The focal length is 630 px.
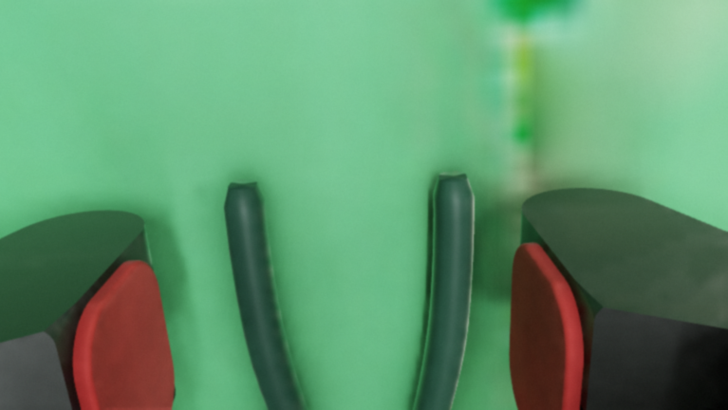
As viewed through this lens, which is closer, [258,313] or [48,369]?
[48,369]

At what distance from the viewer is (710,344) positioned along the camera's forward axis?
78 millimetres

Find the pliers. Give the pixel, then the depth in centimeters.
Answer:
(258, 333), 14.4 centimeters

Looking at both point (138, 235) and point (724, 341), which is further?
point (138, 235)

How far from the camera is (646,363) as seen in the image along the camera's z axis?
83 millimetres

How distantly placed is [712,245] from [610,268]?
1.9 centimetres

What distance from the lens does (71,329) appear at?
0.09 m

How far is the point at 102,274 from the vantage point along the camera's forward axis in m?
0.10

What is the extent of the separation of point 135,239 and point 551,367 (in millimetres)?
74

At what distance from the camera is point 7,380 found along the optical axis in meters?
0.08

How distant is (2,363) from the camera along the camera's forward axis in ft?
0.27

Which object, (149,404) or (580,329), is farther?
(149,404)

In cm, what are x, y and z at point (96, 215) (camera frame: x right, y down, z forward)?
(-5.3, 0.2, 12.5)

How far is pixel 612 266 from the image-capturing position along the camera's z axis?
0.09 m

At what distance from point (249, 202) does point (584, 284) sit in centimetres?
7.2

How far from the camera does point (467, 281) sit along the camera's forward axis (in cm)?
14.0

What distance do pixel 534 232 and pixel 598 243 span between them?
0.01 meters

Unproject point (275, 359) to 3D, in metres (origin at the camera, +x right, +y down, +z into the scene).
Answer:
(-0.021, 0.036, 0.147)
